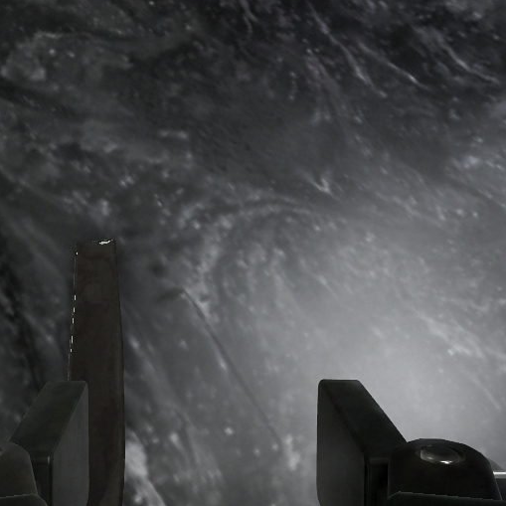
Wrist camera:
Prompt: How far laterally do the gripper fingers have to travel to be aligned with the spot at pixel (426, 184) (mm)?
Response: About 96 mm right.

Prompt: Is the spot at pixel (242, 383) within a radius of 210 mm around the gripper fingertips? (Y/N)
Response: Y

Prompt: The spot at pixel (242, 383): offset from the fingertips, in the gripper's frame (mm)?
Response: Move the gripper 17 mm right, 34 mm down and 149 mm forward.

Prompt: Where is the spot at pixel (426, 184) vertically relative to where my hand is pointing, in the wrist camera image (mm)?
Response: 39 mm up relative to the gripper axis.

